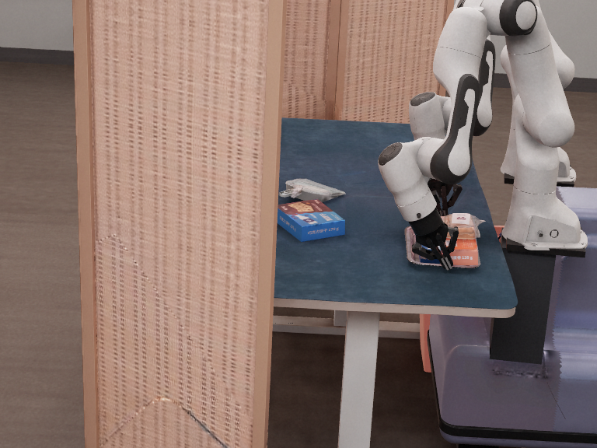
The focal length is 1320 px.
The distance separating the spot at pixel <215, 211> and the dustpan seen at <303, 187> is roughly 0.91 m.
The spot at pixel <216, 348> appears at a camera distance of 2.92 m.
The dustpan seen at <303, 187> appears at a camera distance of 3.68 m.
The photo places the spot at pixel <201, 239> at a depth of 2.84 m.
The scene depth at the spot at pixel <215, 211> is 2.80 m.
